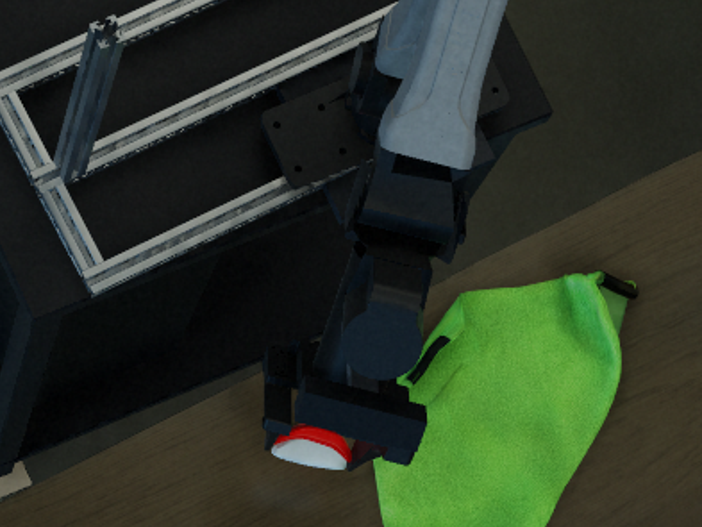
Am I right that the green cloth at (499, 472) is closer to the camera than pixel (59, 408), or not?
=> yes
Farther one, pixel (329, 506) or pixel (156, 359)?
=> pixel (156, 359)
Pick the nearer of pixel (409, 193) and pixel (699, 168).
=> pixel (409, 193)
